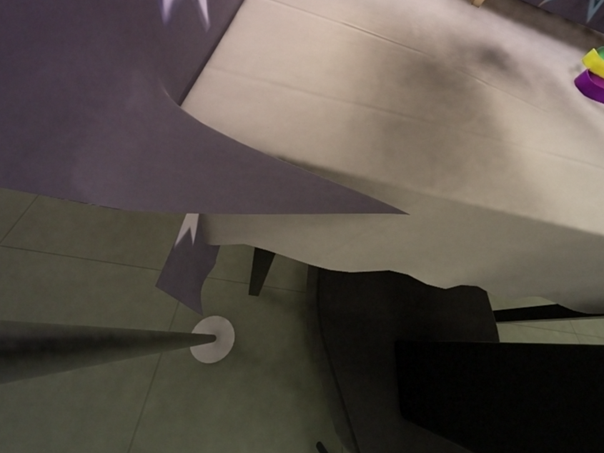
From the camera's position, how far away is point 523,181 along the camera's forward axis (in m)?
0.166

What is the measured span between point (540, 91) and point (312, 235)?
12.45 inches

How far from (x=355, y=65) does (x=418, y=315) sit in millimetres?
640

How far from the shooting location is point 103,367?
22.36 inches

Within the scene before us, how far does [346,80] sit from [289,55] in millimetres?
48

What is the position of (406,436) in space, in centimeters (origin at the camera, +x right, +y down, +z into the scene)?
(22.7, 46.9, 46.4)

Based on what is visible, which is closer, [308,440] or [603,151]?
[603,151]

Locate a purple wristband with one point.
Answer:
[592, 88]

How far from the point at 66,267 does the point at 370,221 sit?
0.986 metres

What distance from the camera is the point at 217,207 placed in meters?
0.069

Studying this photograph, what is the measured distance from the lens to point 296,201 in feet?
0.281

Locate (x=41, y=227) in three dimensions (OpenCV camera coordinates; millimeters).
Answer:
(-920, 8, 691)

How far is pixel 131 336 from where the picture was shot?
0.155m

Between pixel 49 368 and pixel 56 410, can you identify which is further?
pixel 56 410

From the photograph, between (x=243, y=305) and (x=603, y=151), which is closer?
(x=603, y=151)

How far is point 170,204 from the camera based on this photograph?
0.062m

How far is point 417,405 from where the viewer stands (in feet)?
1.459

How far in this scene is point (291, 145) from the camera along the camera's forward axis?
0.123m
